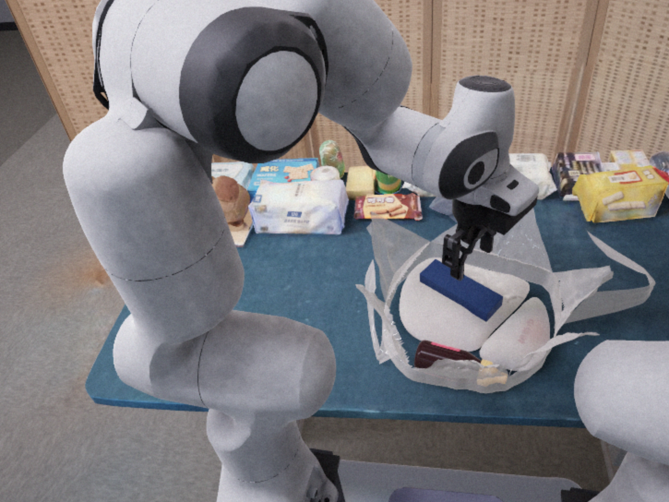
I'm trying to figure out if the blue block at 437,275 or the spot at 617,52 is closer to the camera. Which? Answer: blue block at 437,275
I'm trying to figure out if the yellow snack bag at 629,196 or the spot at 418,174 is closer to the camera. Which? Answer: spot at 418,174
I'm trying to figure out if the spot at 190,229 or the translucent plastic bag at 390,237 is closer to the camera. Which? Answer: spot at 190,229
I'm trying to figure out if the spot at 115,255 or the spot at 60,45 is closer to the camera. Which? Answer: spot at 115,255
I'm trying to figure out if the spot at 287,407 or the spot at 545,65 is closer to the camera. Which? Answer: spot at 287,407
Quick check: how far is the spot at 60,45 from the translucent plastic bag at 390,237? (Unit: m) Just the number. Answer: 1.261
